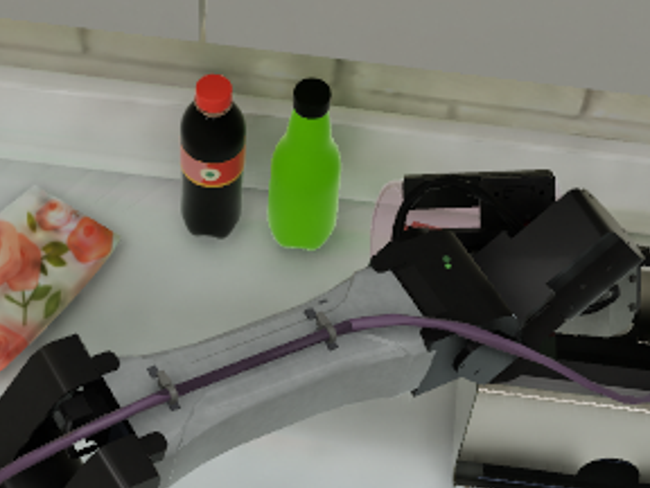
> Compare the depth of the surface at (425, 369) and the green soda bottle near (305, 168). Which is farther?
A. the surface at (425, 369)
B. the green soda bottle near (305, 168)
B
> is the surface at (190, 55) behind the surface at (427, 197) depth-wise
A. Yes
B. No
A
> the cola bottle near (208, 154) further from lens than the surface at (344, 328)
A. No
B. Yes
B
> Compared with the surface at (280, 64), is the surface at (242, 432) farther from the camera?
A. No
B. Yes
A
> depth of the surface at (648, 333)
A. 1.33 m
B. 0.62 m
A
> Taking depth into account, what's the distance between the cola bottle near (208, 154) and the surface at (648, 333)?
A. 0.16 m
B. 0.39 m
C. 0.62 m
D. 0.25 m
B
